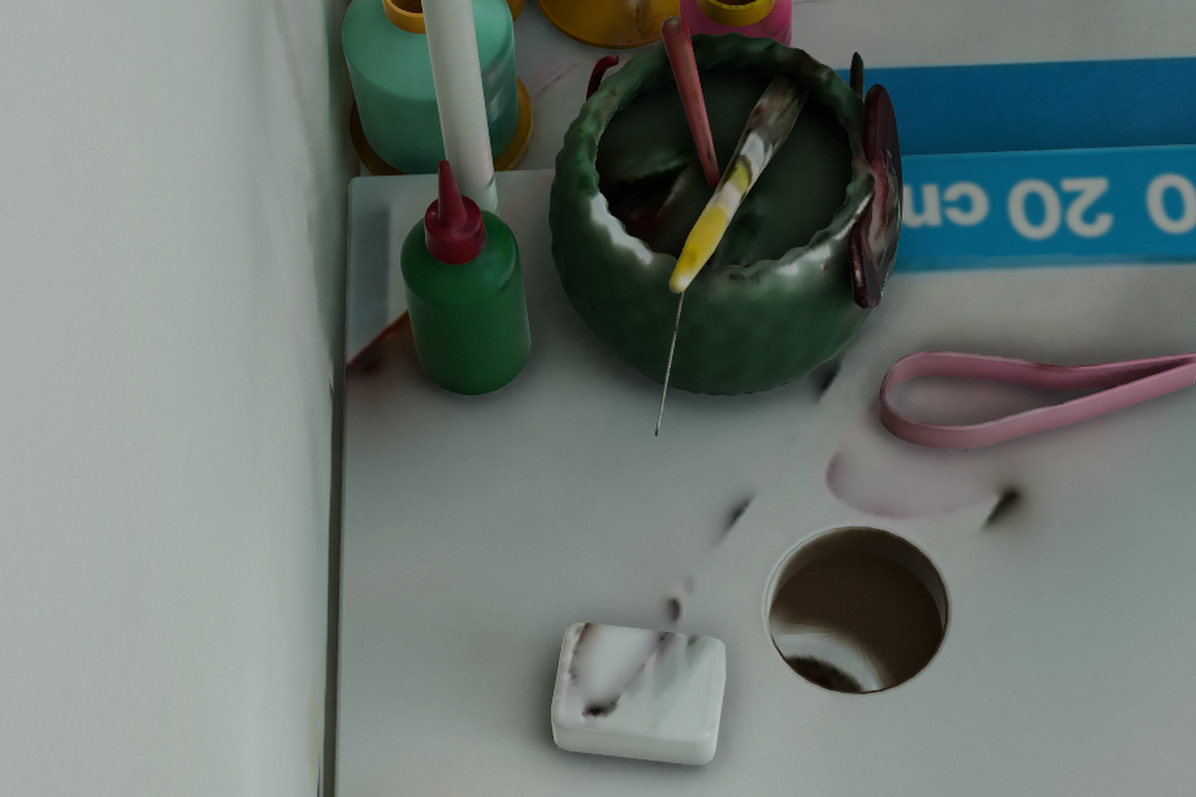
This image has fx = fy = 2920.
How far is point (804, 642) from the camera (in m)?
1.046
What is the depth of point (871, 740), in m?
1.006
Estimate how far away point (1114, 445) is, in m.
1.068
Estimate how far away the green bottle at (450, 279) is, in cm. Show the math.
Real span ≈ 4.1 cm
Endpoints: (403, 286), (521, 269)
Span in pixels = √((521 - 403)² + (286 - 269)²) = 119 px
Depth = focal length × real span / span in pixels = 2920 × 4.1 / 119 = 100.6 cm
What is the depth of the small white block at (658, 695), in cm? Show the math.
Real span ≈ 5.7 cm
Endpoints: (555, 684), (722, 703)
Span in pixels = √((722 - 555)² + (703 - 684)²) = 168 px
Depth = focal length × real span / span in pixels = 2920 × 5.7 / 168 = 99.1 cm
